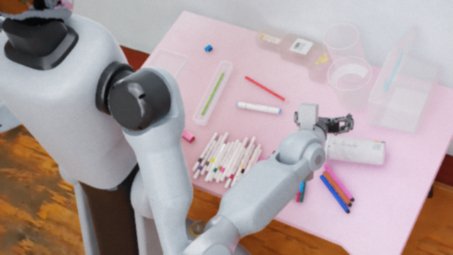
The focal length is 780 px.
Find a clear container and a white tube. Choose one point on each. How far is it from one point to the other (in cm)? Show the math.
Clear container: at (353, 76), depth ≈ 216.9 cm
White tube: at (360, 147), depth ≈ 200.2 cm
Offset in the image plane ≈ 19.4 cm
Depth offset = 216.9 - 200.2 = 16.7 cm
Distance = sqrt(offset in the image plane^2 + depth offset^2) = sqrt(19.4^2 + 16.7^2) = 25.6 cm
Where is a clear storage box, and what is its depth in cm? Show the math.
Pixel: (391, 89)
Edges: (380, 71), (434, 93)
Apparent size = sqrt((434 - 380)^2 + (93 - 71)^2) = 58 px
True size ≈ 16.3 cm
Distance from the camera = focal length * true size / apparent size = 780 * 16.3 / 58 = 219.2 cm
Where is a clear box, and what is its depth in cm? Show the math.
Pixel: (266, 37)
Edges: (266, 50), (273, 27)
Apparent size = sqrt((273 - 266)^2 + (50 - 27)^2) = 24 px
True size ≈ 7.2 cm
Distance from the camera = focal length * true size / apparent size = 780 * 7.2 / 24 = 234.0 cm
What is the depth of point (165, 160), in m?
1.449
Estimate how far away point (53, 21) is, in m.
1.416
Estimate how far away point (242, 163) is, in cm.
209.9
